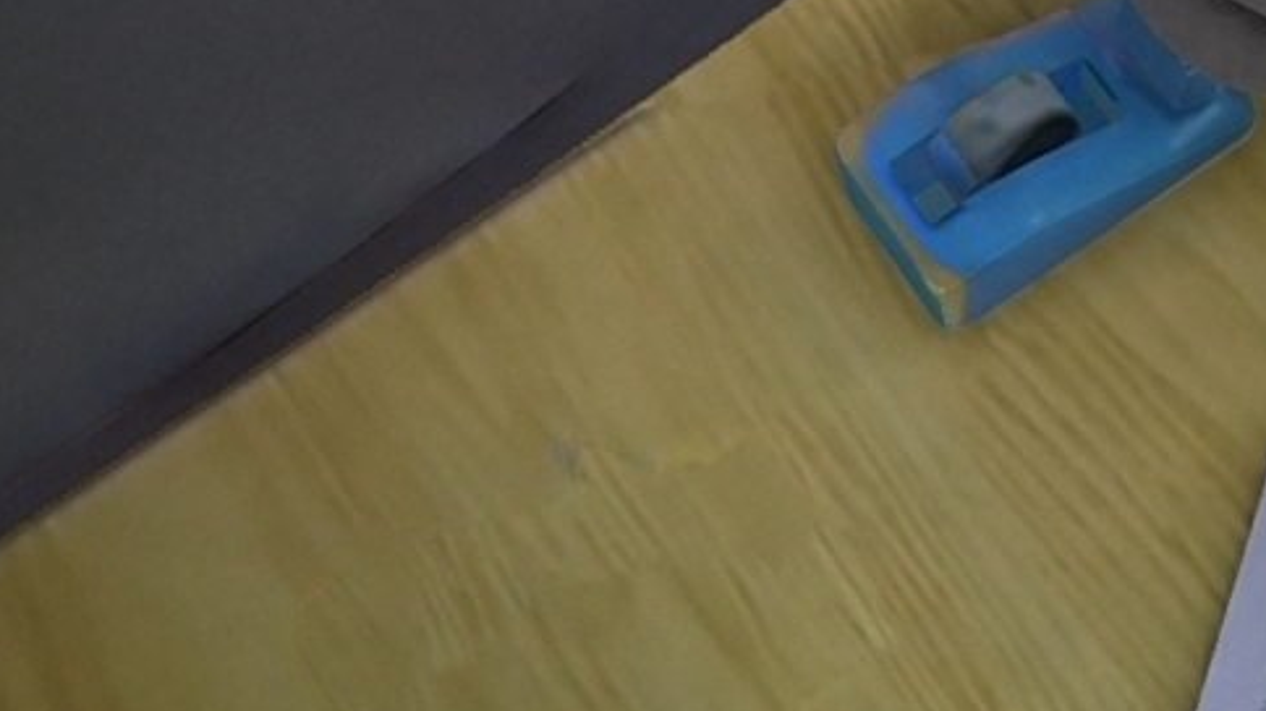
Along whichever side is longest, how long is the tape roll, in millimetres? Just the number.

38

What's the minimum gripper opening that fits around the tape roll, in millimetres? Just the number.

22

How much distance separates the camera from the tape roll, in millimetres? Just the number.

611

